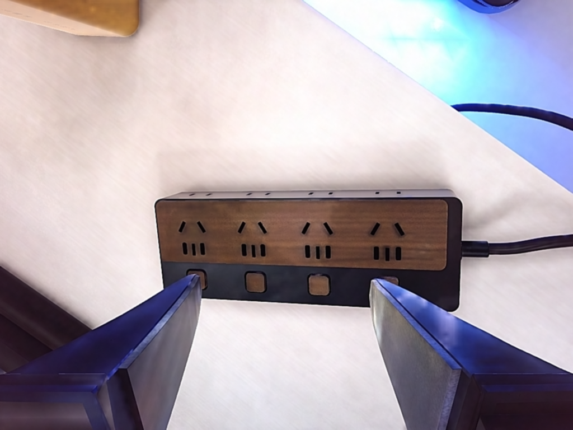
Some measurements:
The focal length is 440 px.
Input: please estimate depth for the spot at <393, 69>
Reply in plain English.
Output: The spot at <393, 69> sits 0.266 metres from the camera.
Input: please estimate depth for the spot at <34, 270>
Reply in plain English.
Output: The spot at <34, 270> sits 0.366 metres from the camera.
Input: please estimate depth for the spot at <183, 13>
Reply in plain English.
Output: The spot at <183, 13> sits 0.290 metres from the camera.
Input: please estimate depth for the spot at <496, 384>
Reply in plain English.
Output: The spot at <496, 384> sits 0.092 metres from the camera.
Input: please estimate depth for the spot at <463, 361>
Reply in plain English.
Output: The spot at <463, 361> sits 0.101 metres from the camera.
